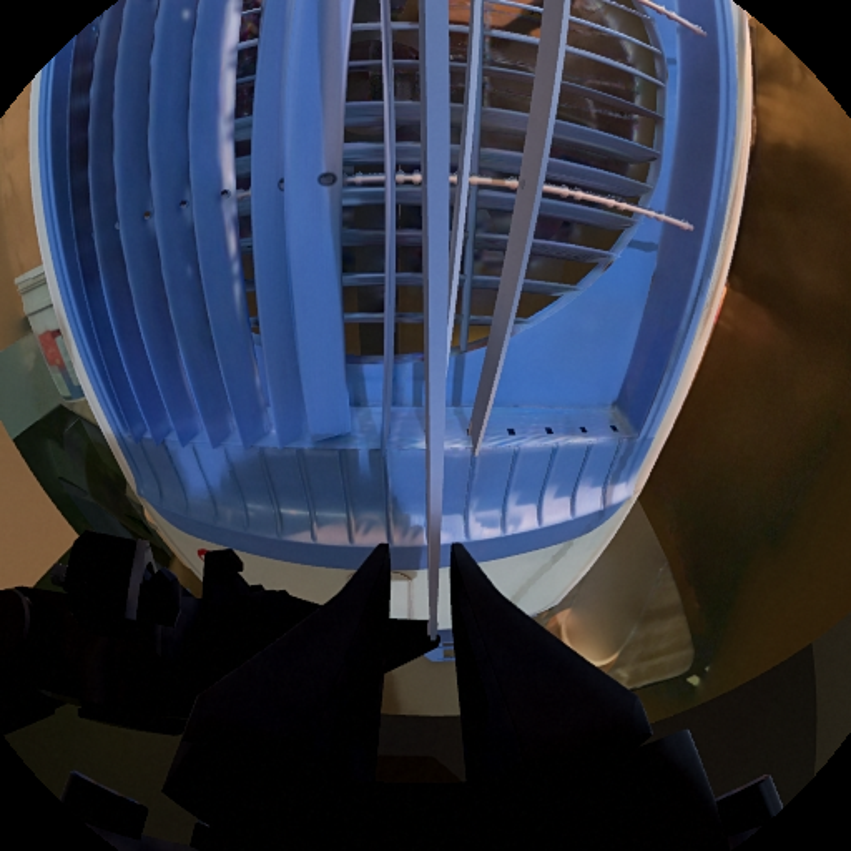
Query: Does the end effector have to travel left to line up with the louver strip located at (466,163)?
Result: no
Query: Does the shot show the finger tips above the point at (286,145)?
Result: no
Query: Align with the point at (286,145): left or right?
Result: left
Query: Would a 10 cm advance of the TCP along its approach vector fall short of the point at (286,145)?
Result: no
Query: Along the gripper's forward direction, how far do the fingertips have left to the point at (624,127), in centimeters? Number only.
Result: 27.7
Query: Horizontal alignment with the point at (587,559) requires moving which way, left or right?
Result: right
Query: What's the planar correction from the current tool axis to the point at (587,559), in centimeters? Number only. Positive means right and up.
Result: (18.4, -20.0)
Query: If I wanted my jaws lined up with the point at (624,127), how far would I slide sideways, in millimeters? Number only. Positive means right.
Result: 217
